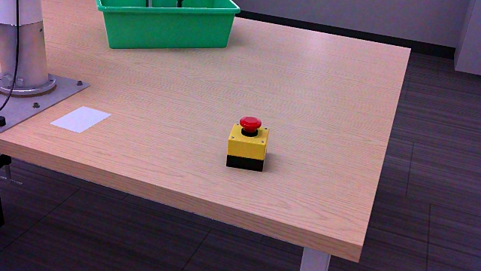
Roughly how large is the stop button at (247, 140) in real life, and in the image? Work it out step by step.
Real size ≈ 9.6 cm
Endpoints: (243, 169), (251, 116)
Size in the image = sqrt((251 - 243)^2 + (169 - 116)^2) = 54 px
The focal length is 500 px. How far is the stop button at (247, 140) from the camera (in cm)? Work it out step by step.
Distance from the camera = focal length * real size / size in the image = 500 * 9.6 / 54 = 88.9 cm
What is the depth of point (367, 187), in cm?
88.2
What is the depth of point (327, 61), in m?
1.496
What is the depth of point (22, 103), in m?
1.055
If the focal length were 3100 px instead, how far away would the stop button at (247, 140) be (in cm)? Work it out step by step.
Distance from the camera = focal length * real size / size in the image = 3100 * 9.6 / 54 = 551.1 cm
